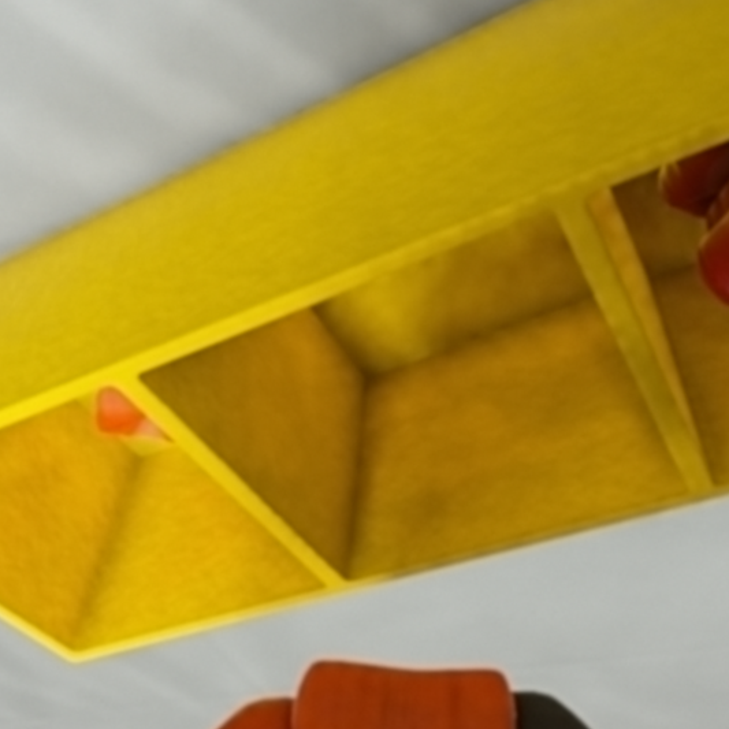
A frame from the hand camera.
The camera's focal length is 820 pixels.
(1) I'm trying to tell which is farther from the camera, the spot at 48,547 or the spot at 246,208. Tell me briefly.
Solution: Looks like the spot at 48,547.
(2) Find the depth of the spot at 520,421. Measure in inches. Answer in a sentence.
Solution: I'd estimate 4.5 in.
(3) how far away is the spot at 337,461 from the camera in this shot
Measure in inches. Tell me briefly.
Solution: Around 4.8 in.
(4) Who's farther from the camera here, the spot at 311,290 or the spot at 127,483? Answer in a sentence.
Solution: The spot at 127,483 is deeper.
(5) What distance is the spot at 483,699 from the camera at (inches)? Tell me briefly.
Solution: About 3.0 in.
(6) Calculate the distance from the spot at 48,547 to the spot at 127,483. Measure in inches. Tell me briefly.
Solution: About 0.9 in apart.
